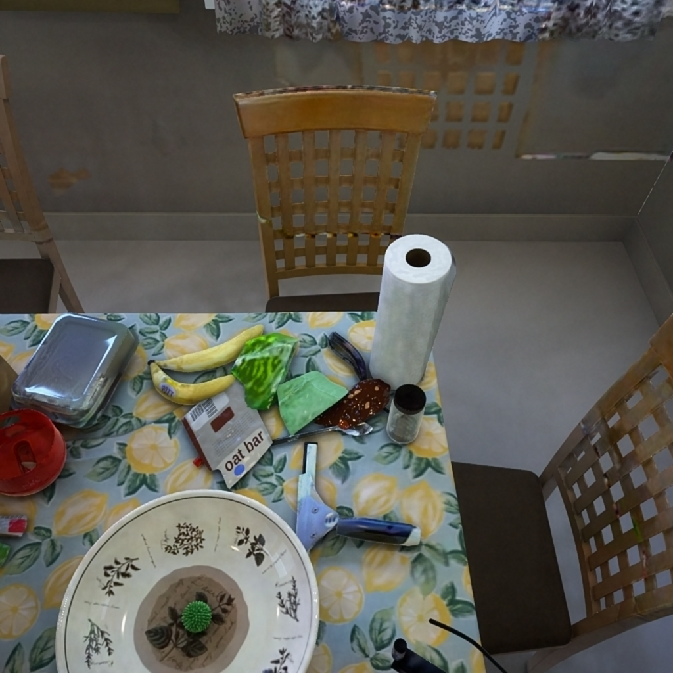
Can you tell how far the squeegee located at (311, 519) is from the camera, in cm?

93.8 centimetres

How far does the spot at pixel (46, 598) lie from the point of view of this shot, in cm?

87.4 centimetres

I wonder if the red hollow cylinder located at (43, 440) is further away from the camera than the chair located at (507, 516). True or false?

False

Farther one, the spot at pixel (301, 129) or the paper towel roll located at (411, 268)?

The spot at pixel (301, 129)

In three-dimensional space, how far apart are the clear lidded food container located at (94, 367) and the red hollow cylinder located at (43, 440), in cm?

13.8 centimetres

Work out how far the clear lidded food container located at (94, 367) is from the camera's viewpoint. Measure in cm.

102.9 centimetres

